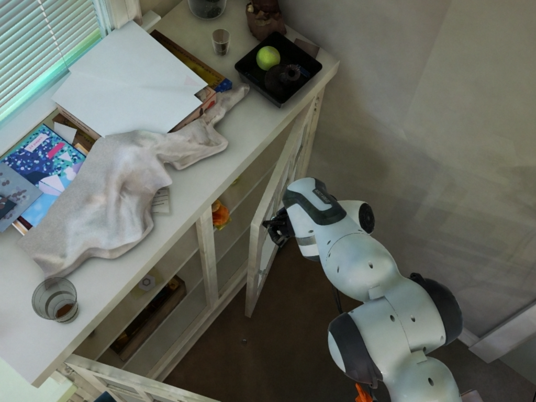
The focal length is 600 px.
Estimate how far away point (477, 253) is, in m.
1.94
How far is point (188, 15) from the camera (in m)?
1.71
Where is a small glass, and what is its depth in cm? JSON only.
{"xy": [222, 38], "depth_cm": 164.3}
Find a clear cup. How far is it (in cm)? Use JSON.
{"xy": [54, 295], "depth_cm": 130.3}
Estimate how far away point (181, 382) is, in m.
2.32
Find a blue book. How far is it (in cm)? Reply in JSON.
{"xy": [40, 168], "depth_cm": 140.3}
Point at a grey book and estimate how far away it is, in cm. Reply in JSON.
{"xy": [8, 188], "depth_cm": 137.3}
